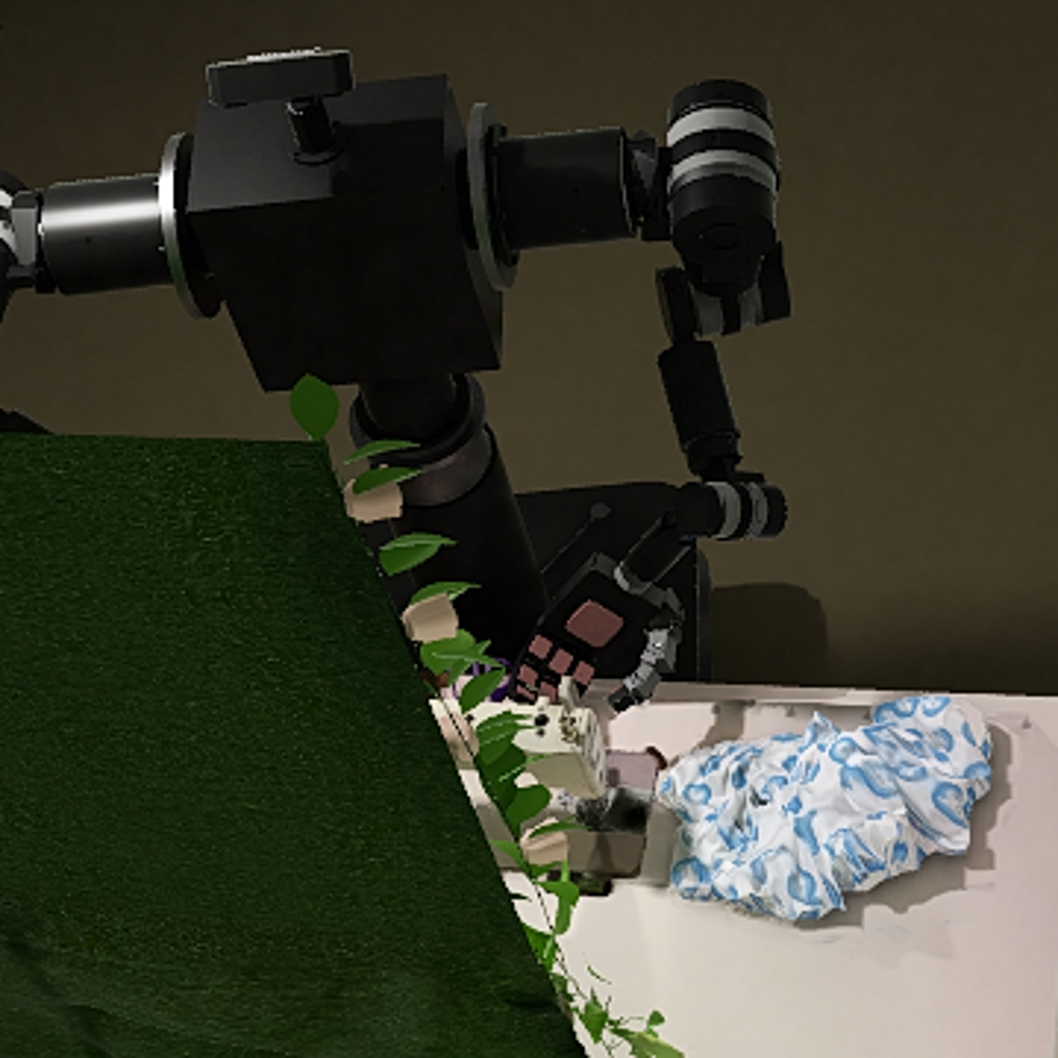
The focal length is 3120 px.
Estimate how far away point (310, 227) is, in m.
3.57
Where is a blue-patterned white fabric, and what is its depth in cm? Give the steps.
Position in the image: (850, 833)
Edges: (673, 861), (986, 759)
Size in pixels = √((986 - 673)² + (861 - 759)²) = 329 px
Real size ≈ 41.7 cm
Depth = focal length · real size / size in pixels = 3120 · 41.7 / 329 = 395.5 cm
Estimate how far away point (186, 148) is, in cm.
365.8
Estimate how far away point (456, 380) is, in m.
3.99
